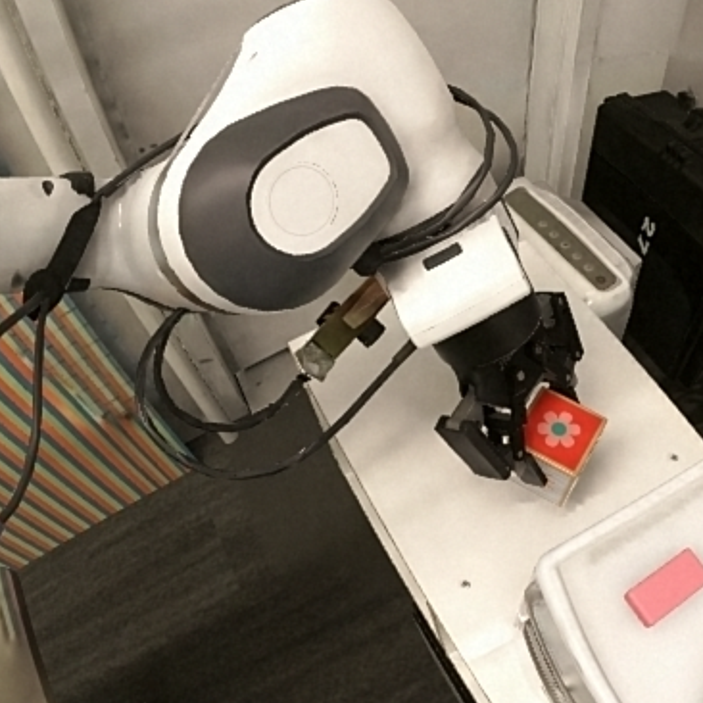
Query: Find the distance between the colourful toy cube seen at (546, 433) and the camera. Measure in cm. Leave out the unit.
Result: 40.6
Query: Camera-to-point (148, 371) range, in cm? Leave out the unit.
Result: 131.9
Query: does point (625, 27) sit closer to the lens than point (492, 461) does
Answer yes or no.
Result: No.
